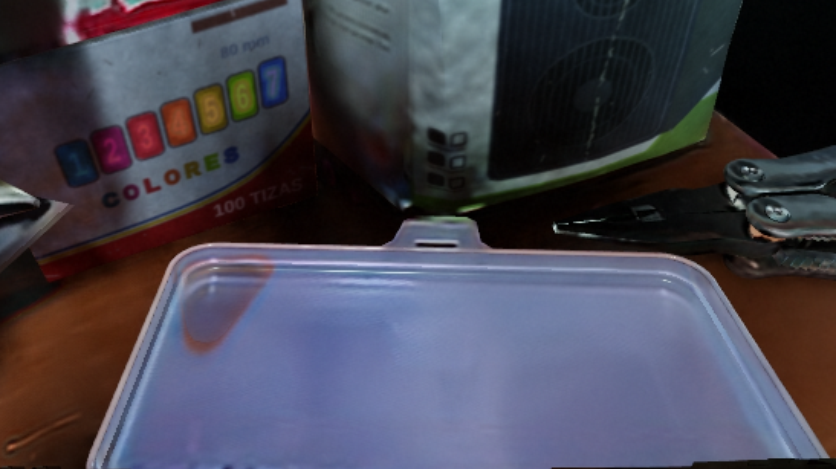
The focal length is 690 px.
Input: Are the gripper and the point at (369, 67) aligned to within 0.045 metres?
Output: yes
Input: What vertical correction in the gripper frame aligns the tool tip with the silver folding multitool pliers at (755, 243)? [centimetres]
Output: 2.9 centimetres down
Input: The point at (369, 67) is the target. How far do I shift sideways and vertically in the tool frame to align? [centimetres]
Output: 0.7 centimetres right and 1.9 centimetres up
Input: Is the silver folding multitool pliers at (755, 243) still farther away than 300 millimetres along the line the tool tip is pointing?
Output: no
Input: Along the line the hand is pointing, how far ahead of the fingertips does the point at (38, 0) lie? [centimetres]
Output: 11.5 centimetres
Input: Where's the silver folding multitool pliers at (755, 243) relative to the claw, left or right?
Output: right
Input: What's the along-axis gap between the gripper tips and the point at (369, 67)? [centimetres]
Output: 14.6 centimetres
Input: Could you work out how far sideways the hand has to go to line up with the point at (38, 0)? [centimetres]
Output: 7.3 centimetres left
